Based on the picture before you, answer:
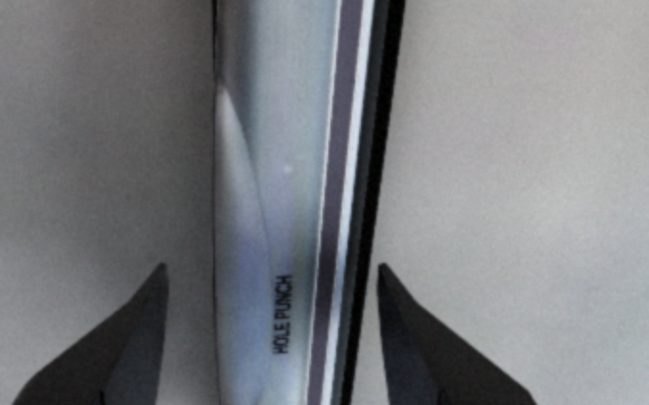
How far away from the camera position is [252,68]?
0.154 m

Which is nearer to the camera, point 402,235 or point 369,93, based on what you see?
point 369,93

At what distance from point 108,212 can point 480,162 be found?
142 millimetres

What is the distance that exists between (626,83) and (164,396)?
0.236m

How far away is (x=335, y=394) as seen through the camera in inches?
10.12

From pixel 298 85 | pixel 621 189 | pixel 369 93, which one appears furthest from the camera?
pixel 621 189

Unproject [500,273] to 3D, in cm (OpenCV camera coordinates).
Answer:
(7.1, 2.9, 25.4)

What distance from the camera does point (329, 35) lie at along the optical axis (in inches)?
6.05

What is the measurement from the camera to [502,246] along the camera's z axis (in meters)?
0.246

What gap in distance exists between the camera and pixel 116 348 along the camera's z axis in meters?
0.159

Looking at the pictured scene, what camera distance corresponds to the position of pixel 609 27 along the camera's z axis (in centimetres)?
19.9

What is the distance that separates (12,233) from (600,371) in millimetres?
262

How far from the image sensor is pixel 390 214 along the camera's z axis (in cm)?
23.5

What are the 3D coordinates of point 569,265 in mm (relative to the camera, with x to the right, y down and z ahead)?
(98, 25, 253)

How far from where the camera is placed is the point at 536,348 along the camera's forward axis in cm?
27.8

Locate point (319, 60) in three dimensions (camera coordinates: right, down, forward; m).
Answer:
(-0.001, -0.037, 0.157)

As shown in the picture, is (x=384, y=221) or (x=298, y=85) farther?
(x=384, y=221)

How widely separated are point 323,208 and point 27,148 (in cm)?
11.4

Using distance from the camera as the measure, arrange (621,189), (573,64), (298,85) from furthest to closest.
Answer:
1. (621,189)
2. (573,64)
3. (298,85)

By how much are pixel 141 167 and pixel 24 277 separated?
0.077 metres

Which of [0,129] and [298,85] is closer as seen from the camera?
[298,85]

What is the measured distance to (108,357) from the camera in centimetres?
15.5

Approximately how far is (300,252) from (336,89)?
2.15 inches
